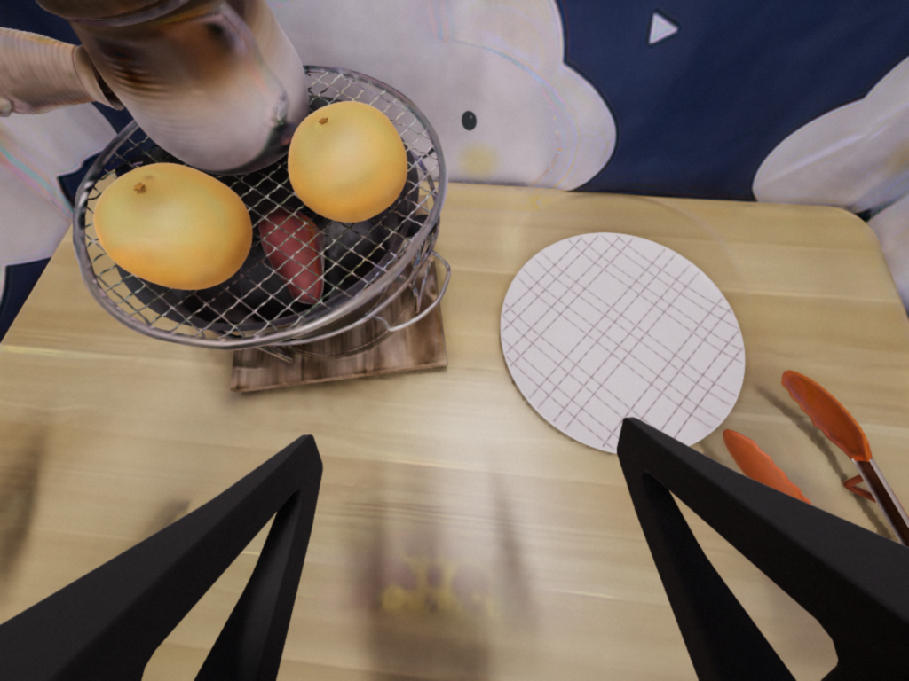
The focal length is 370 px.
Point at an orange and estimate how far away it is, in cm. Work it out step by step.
Pixel: (161, 207)
Opposite edges: (146, 280), (200, 172)
Apparent span = √((200 - 146)² + (280 - 172)²) = 121 px
Physical span ≈ 6.7 cm
Distance from the camera = focal length × physical span / apparent span = 370 × 6.7 / 121 = 20.5 cm
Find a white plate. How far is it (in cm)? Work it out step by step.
Pixel: (578, 309)
Opposite edges: (503, 354), (739, 328)
Apparent span = √((739 - 503)² + (354 - 328)²) = 237 px
Physical span ≈ 25.2 cm
Distance from the camera = focal length × physical span / apparent span = 370 × 25.2 / 237 = 39.3 cm
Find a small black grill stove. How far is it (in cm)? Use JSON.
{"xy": [359, 314], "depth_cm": 34.0}
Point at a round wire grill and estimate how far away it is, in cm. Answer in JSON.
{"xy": [304, 325], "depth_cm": 21.4}
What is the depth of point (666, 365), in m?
0.387
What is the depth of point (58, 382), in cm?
39.9
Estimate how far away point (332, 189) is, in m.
0.215
